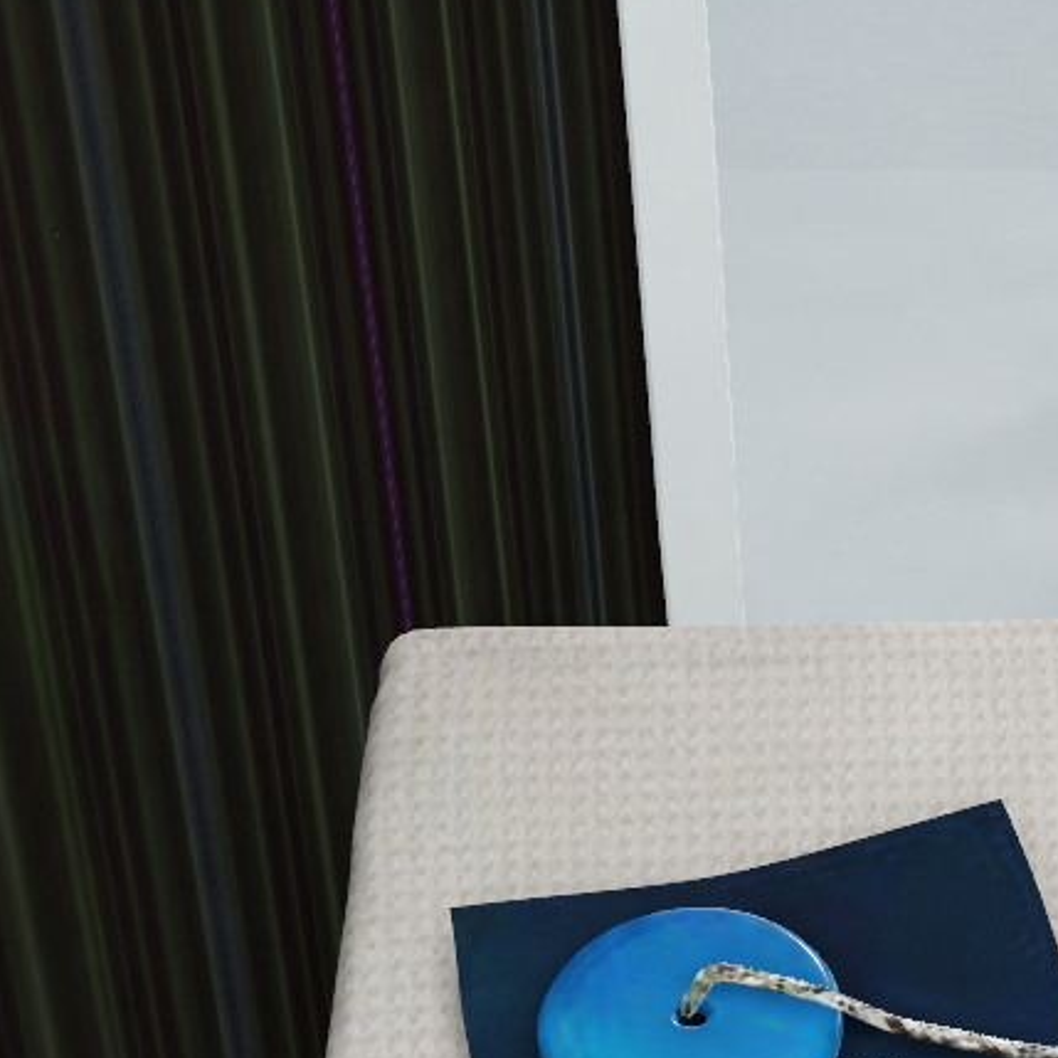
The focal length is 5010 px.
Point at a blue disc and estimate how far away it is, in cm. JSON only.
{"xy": [612, 990], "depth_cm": 168.9}
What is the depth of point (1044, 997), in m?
1.69
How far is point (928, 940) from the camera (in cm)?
171.2
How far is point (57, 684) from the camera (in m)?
1.93
